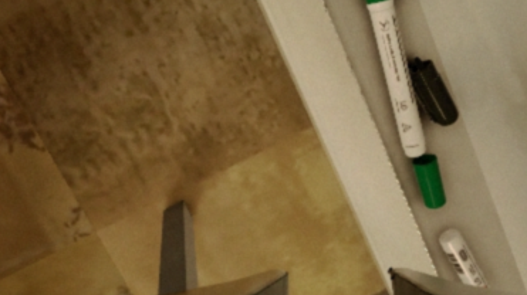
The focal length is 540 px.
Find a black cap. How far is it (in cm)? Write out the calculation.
Position in the image: (436, 97)
Edges: (414, 58), (448, 126)
Apparent span = sqrt((448 - 414)**2 + (126 - 58)**2) = 76 px
Actual span ~ 4.7 cm
Distance from the camera = focal length * actual span / apparent span = 540 * 4.7 / 76 = 33.4 cm
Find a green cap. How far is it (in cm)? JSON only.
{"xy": [433, 189], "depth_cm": 33.1}
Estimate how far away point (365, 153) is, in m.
0.84
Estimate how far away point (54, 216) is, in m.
1.06
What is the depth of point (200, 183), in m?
1.13
